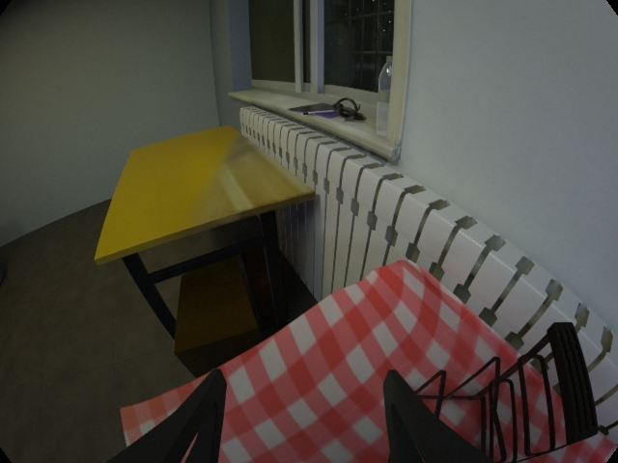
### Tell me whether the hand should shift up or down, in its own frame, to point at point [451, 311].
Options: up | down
down

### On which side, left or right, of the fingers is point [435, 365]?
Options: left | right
right

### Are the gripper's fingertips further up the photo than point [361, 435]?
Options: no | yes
yes

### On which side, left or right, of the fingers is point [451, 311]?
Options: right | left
right

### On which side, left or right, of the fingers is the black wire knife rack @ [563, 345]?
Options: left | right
right

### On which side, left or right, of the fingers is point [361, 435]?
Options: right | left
right

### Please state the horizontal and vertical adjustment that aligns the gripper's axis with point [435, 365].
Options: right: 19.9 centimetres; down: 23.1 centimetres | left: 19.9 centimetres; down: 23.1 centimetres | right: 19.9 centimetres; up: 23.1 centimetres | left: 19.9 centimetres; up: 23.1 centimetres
right: 19.9 centimetres; down: 23.1 centimetres

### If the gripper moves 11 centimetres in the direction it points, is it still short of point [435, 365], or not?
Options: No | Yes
Yes

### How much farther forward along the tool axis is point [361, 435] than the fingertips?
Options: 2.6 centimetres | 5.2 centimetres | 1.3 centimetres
5.2 centimetres

